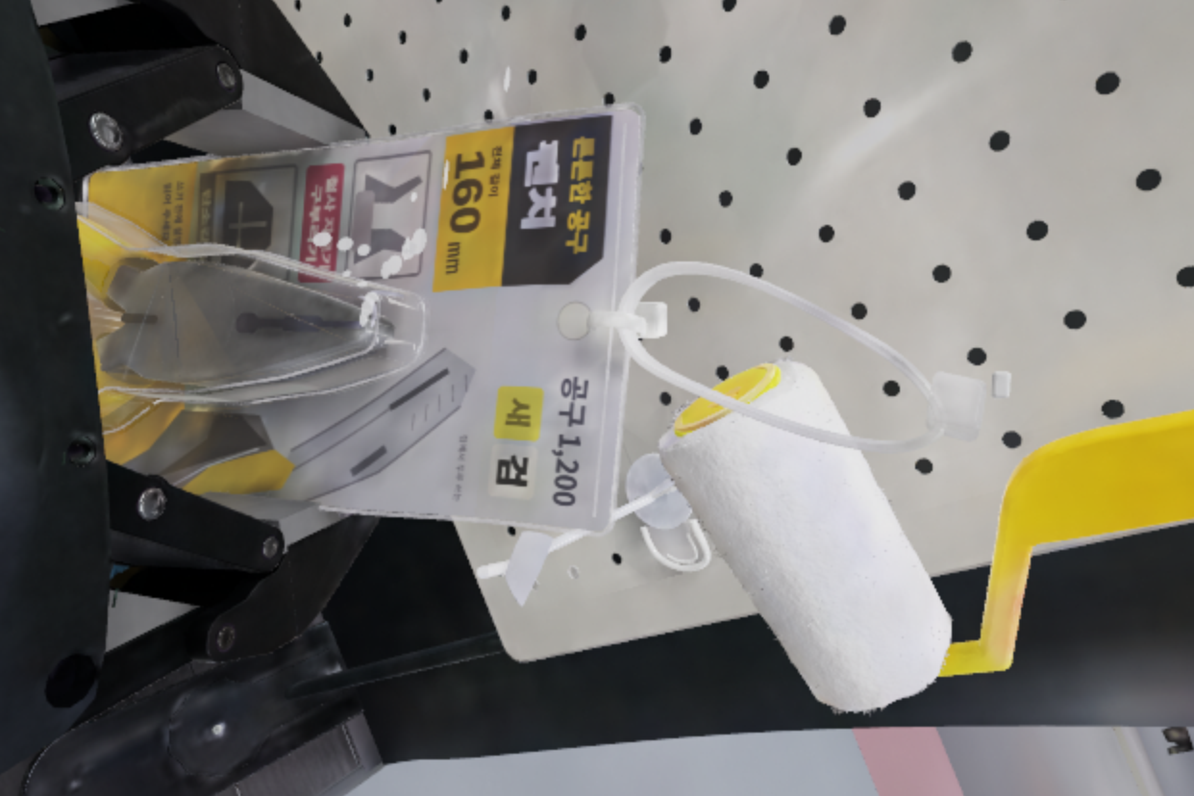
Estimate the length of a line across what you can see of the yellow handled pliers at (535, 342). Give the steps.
True size ≈ 7.0 cm
Opposite edges: (507, 117), (559, 532)
Size in pixels = √((559 - 507)² + (532 - 117)²) = 418 px
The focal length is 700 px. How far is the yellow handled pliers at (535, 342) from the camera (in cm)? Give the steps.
Distance = focal length · true size / size in pixels = 700 · 7.0 / 418 = 11.7 cm
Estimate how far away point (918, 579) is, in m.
0.16
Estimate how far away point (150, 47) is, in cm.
10.5
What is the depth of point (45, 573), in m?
0.07
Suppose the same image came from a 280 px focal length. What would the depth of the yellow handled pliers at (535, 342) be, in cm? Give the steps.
Distance = focal length · true size / size in pixels = 280 · 7.0 / 418 = 4.7 cm
